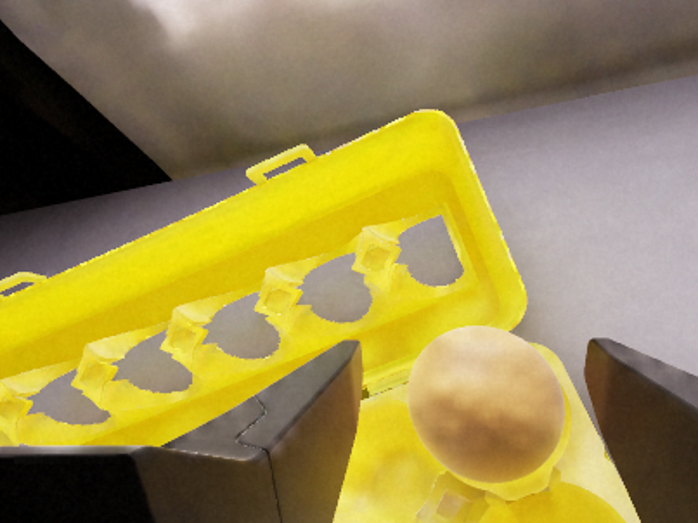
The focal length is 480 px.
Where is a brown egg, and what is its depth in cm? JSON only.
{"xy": [491, 380], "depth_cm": 11.9}
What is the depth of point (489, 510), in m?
0.137
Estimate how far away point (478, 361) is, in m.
0.121
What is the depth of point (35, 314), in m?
0.224
